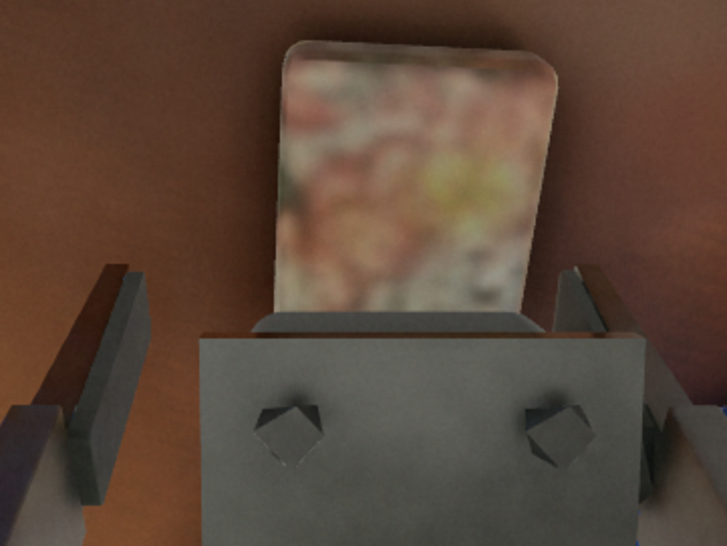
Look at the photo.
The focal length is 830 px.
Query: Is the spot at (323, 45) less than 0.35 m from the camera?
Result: Yes.
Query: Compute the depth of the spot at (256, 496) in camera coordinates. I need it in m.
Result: About 0.052 m.
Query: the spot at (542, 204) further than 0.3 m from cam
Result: No.
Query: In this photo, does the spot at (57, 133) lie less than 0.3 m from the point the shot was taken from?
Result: Yes.
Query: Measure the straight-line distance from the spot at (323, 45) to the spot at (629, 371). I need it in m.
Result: Just about 0.131 m.
